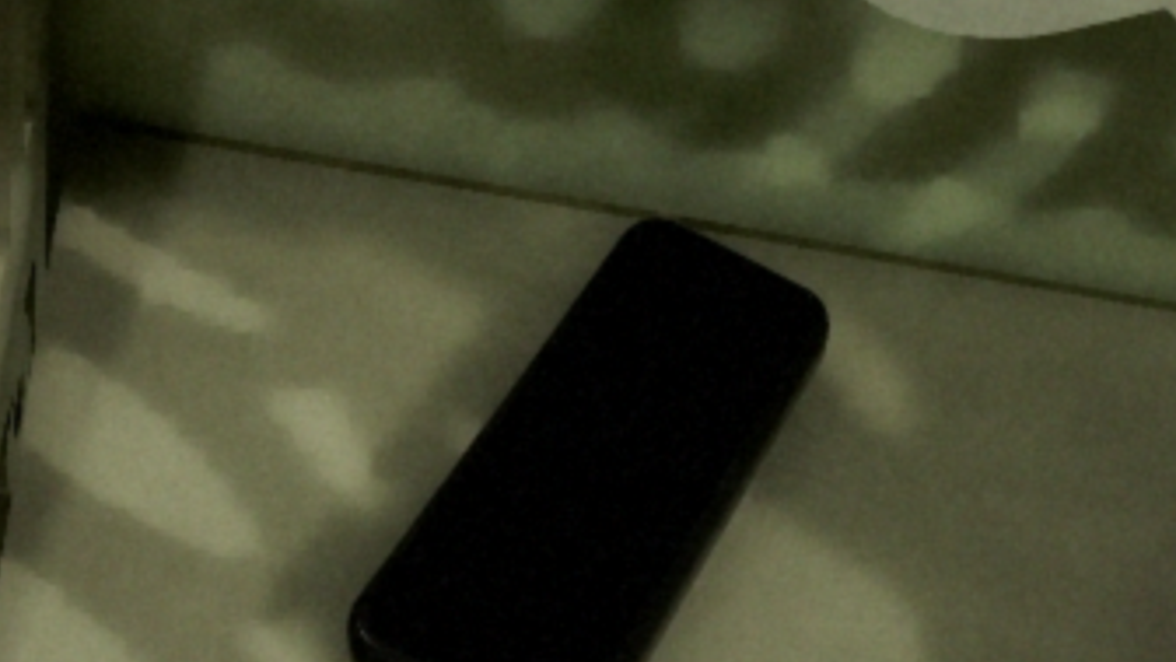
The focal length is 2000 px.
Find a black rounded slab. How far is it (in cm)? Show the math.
Location: (505, 541)
Endpoints: (483, 426), (706, 557)
Size in pixels = √((706 − 483)² + (557 − 426)²) = 259 px
Real size ≈ 5.8 cm
Distance = focal length × real size / size in pixels = 2000 × 5.8 / 259 = 44.8 cm
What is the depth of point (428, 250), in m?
0.49
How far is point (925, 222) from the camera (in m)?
0.54
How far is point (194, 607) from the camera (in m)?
0.42
